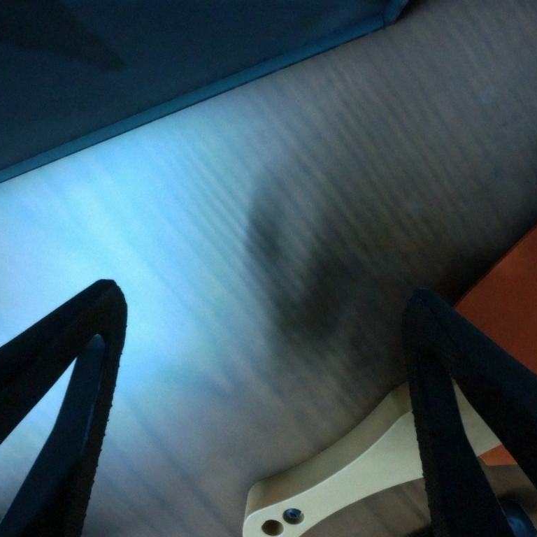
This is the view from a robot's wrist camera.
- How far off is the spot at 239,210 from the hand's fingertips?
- ~0.052 m
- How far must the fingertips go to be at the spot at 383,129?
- ~0.076 m
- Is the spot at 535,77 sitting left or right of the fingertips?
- Right
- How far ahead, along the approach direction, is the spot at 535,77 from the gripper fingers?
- ~0.064 m
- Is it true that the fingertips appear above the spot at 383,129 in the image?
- No
